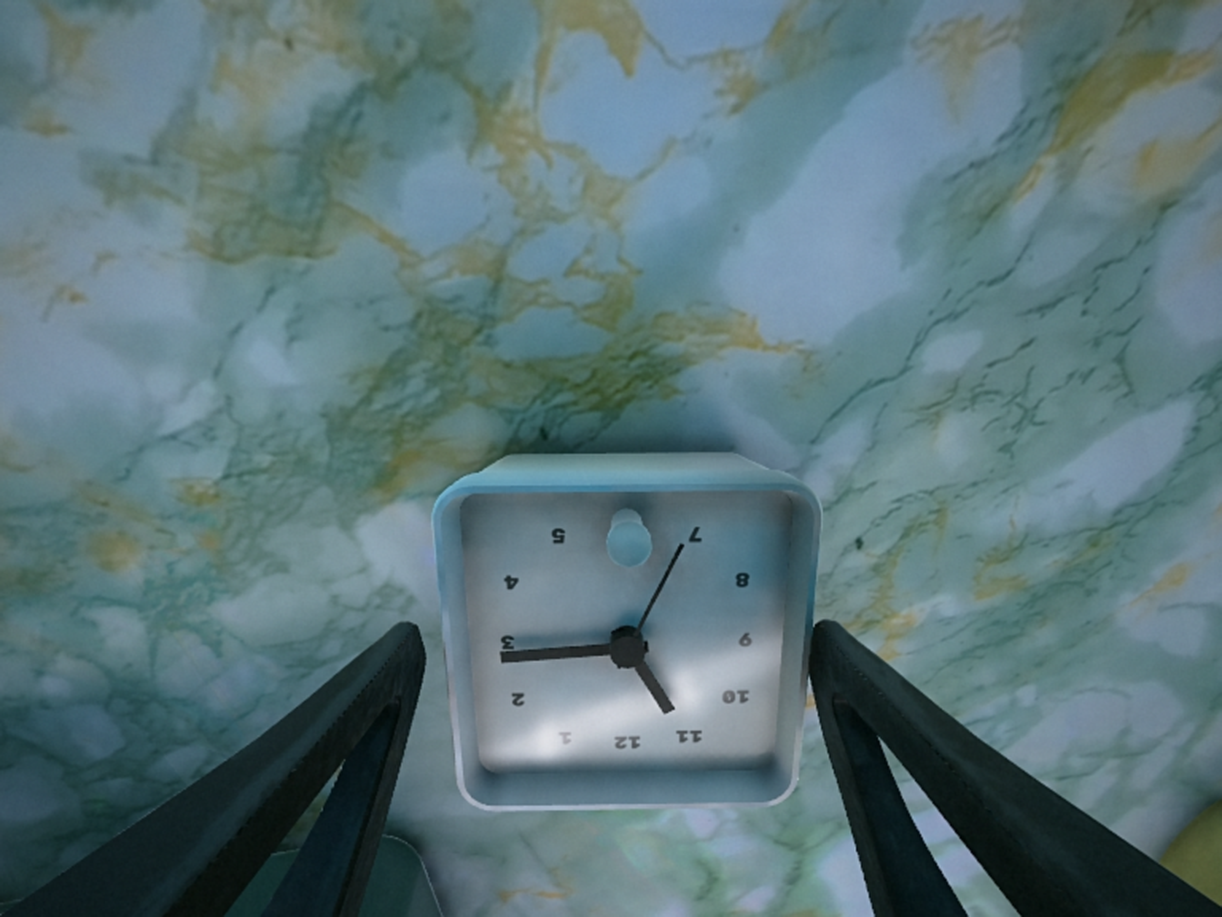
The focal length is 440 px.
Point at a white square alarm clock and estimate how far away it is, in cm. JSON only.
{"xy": [592, 663], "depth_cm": 10.4}
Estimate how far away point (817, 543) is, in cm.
9.1
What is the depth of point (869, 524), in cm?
13.6
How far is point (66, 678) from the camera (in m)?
0.14
